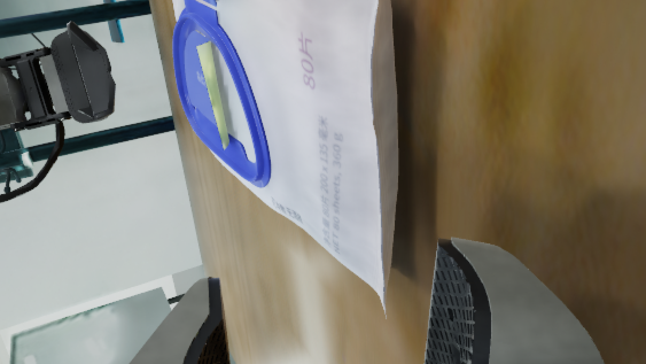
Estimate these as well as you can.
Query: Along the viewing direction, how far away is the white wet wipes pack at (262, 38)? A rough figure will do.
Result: 0.20 metres
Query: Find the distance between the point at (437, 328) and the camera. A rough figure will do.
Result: 0.11 metres
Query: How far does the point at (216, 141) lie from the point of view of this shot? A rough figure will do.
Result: 0.28 metres
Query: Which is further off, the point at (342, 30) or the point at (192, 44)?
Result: the point at (192, 44)
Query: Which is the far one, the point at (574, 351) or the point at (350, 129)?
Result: the point at (350, 129)
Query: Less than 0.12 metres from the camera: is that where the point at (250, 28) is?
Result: no
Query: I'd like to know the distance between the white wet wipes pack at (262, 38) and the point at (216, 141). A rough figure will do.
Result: 0.09 metres
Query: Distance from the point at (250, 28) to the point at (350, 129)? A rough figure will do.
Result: 0.06 metres
